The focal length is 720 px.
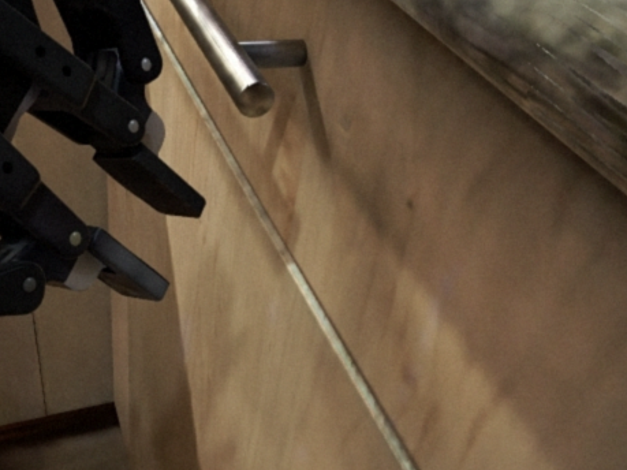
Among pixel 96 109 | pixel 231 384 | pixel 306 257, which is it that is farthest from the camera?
pixel 231 384

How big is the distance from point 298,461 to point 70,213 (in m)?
0.151

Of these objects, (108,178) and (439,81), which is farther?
(108,178)

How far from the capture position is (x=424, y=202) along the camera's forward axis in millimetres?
187

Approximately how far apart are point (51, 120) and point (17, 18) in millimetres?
45

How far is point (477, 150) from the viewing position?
0.540 feet

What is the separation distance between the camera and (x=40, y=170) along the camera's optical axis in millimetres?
673

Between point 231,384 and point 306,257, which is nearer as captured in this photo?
point 306,257

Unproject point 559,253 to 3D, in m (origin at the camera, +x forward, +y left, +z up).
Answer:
(0.145, -0.048, -0.004)

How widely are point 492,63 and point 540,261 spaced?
0.182ft

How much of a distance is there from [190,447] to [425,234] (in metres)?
0.363

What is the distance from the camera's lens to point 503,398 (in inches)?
6.57

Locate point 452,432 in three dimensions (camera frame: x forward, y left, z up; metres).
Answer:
(0.188, -0.036, -0.051)

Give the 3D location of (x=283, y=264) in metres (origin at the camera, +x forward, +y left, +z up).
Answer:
(0.284, 0.012, -0.012)

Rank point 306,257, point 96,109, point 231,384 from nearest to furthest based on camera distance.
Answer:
point 96,109, point 306,257, point 231,384

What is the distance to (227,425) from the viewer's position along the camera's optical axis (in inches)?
15.65

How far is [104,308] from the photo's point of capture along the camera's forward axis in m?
0.812

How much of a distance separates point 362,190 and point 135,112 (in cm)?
7.3

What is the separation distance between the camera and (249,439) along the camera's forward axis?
0.361 meters

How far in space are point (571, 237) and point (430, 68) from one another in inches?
2.29

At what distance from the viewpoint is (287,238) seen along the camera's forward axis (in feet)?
0.913

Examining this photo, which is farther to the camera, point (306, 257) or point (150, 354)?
point (150, 354)

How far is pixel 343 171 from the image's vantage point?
0.745 ft
